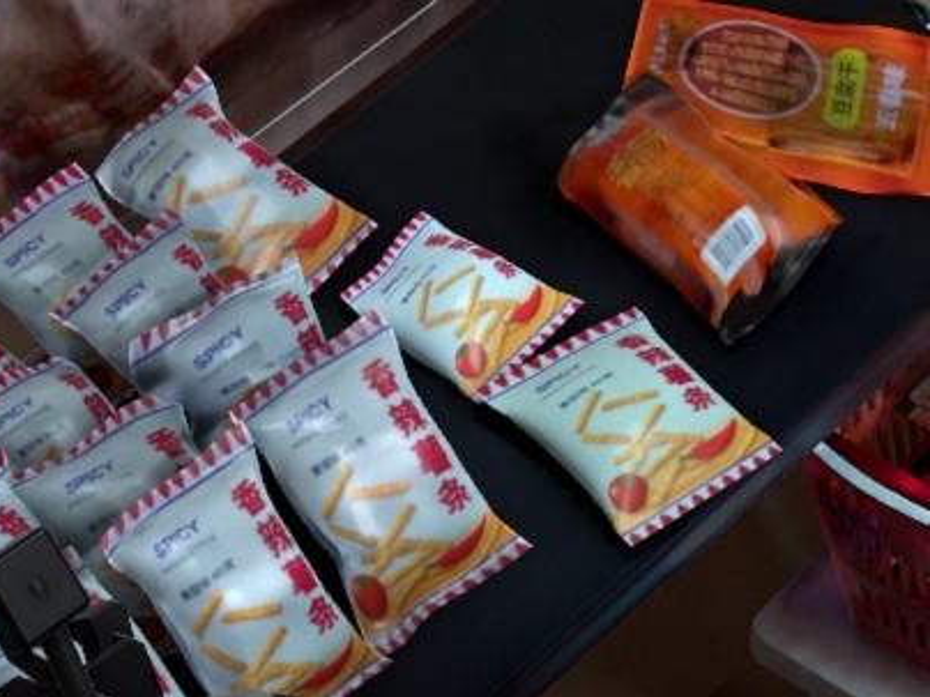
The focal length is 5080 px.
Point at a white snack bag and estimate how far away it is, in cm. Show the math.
Position in the image: (265, 587)
Endpoints: (177, 642), (301, 552)
Apparent size = sqrt((301 - 177)**2 + (642 - 552)**2) = 153 px
Physical size ~ 7.8 cm
Depth = focal length * physical size / apparent size = 5080 * 7.8 / 153 = 259.0 cm
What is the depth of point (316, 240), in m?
2.789
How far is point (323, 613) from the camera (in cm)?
258.8
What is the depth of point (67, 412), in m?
2.653
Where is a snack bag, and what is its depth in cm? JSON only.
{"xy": [578, 412], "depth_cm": 268.7}
